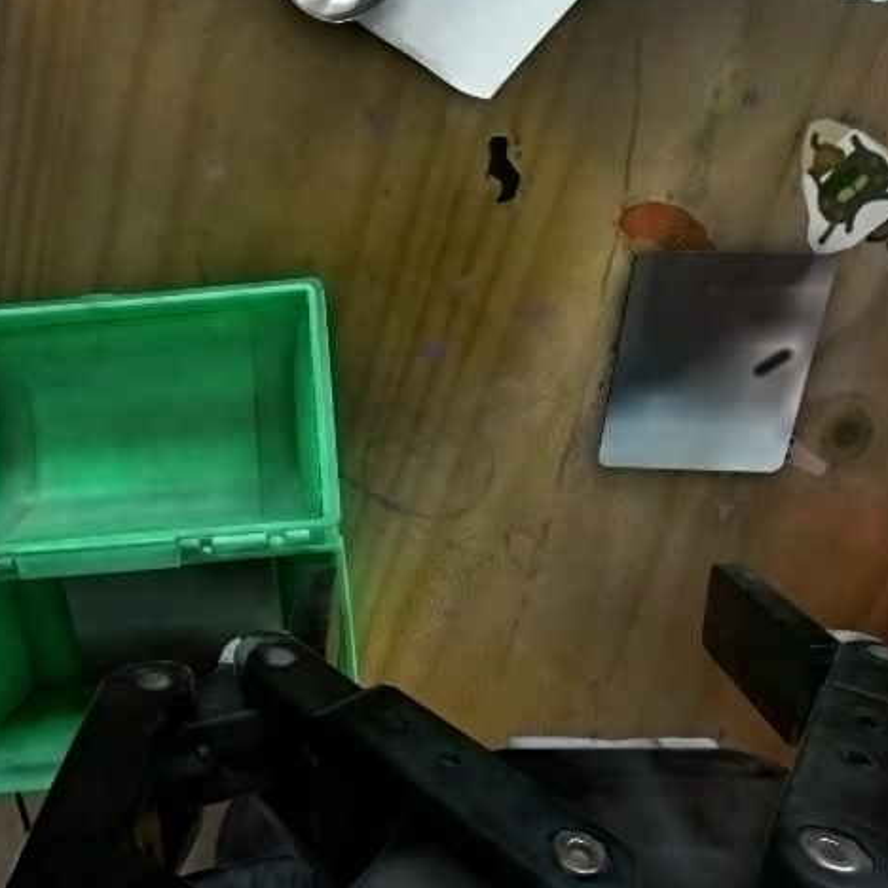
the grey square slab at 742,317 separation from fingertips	13.7 cm
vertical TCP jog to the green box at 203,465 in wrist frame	0.8 cm up
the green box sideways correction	9.5 cm left
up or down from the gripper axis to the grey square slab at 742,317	up
